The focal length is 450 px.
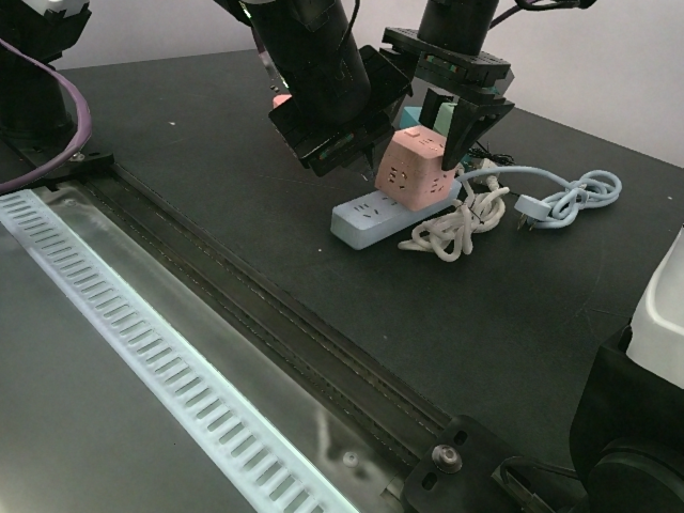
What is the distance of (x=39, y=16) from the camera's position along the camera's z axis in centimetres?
38.8

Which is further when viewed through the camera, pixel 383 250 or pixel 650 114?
pixel 650 114

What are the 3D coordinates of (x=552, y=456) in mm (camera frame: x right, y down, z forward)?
(136, 129, 291)

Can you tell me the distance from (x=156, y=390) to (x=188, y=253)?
0.14 metres

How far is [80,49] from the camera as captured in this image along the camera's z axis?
770 mm

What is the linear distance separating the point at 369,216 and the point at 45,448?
11.93 inches

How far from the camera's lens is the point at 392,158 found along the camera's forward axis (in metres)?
0.45

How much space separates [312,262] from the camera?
1.350 ft

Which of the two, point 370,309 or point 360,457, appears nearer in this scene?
point 360,457

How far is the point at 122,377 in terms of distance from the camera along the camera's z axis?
28.7 centimetres

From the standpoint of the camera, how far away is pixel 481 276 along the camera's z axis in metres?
0.43

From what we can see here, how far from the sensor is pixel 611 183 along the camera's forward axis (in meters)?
0.66

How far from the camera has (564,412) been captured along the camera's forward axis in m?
0.32

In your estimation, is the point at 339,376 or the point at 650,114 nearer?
the point at 339,376

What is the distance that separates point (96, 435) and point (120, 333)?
0.08 meters

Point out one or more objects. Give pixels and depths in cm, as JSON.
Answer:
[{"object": "light blue power strip", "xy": [373, 217], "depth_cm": 43.4}, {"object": "light blue cord", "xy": [522, 168], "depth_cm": 55.1}]

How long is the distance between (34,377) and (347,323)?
21.1cm

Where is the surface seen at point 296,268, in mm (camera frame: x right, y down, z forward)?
(-40, 11, 401)
